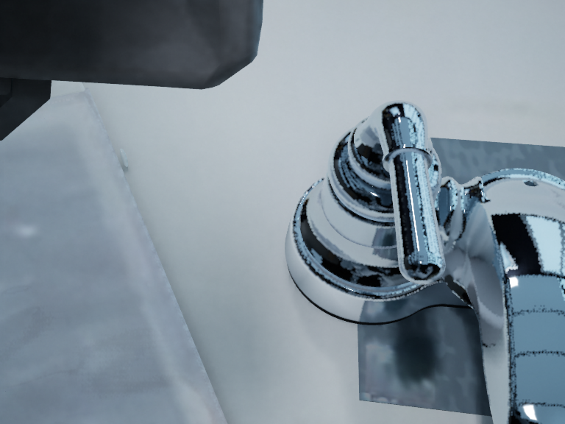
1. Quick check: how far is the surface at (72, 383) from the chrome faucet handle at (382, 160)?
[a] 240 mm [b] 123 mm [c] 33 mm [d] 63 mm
[b] 123 mm
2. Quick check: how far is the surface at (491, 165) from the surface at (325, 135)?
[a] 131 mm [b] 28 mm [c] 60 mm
[c] 60 mm
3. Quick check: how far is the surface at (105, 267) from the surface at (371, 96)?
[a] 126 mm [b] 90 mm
[a] 126 mm
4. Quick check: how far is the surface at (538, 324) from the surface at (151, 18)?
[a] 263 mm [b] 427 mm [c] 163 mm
[a] 263 mm
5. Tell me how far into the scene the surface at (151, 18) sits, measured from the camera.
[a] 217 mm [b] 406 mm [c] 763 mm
[b] 406 mm
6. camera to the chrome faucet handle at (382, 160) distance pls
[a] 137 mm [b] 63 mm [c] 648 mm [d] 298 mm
[c] 648 mm
